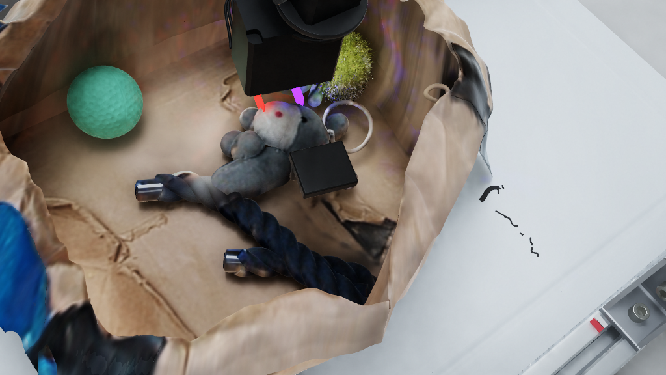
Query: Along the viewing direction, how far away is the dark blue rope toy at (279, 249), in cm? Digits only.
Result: 37.4
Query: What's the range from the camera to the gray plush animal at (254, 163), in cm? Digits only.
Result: 39.2
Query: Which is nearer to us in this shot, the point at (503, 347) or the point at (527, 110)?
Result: point at (503, 347)
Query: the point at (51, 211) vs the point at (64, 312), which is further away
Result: point at (51, 211)
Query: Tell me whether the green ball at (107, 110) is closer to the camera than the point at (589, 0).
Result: yep
